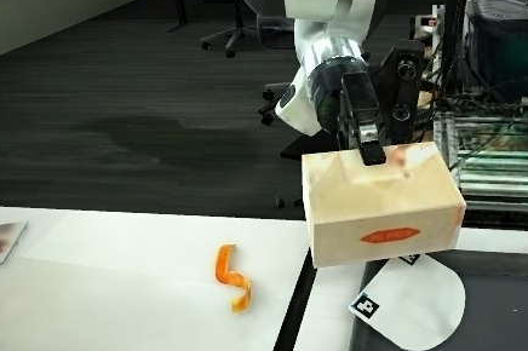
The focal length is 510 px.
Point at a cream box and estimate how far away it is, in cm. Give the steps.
Pixel: (415, 218)
Opposite edges: (305, 212), (460, 191)
Apparent size = √((460 - 305)² + (212 - 191)²) = 156 px
Actual size ≈ 14.0 cm
Depth = focal length × actual size / apparent size = 510 × 14.0 / 156 = 45.8 cm
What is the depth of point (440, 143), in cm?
85.2
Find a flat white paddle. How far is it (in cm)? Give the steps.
Pixel: (411, 289)
Opposite edges: (377, 273), (454, 330)
Apparent size = √((454 - 377)² + (330 - 273)²) = 96 px
Actual size ≈ 9.2 cm
Depth = focal length × actual size / apparent size = 510 × 9.2 / 96 = 48.9 cm
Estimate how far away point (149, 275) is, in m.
0.60
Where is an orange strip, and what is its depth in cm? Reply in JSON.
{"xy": [240, 280], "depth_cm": 57.6}
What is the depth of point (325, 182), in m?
0.46
